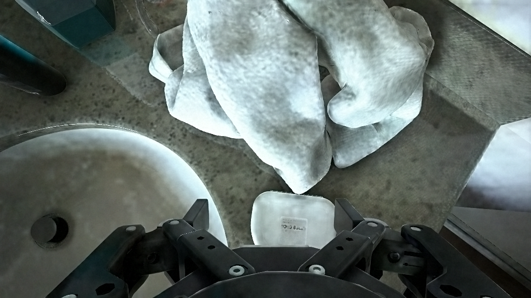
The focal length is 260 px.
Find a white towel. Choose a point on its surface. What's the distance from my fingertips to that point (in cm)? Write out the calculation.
Where the fingertips would meet: pixel (270, 206), depth ≈ 18.6 cm
White towel: pixel (372, 47), depth ≈ 18.3 cm
Ahead = object depth - fingertip depth = 18.3 - 18.6 = -0.3 cm
Right of the fingertips ≈ 7.2 cm
Down from the fingertips ≈ -11.4 cm
Total distance = √(ahead² + right² + down²) = √((-0.3)² + 7.2² + (-11.4)²) = 13.5 cm
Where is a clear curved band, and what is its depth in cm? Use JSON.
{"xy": [143, 15], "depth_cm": 27.8}
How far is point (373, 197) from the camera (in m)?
0.267
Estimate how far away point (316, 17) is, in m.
0.182
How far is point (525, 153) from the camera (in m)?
0.301
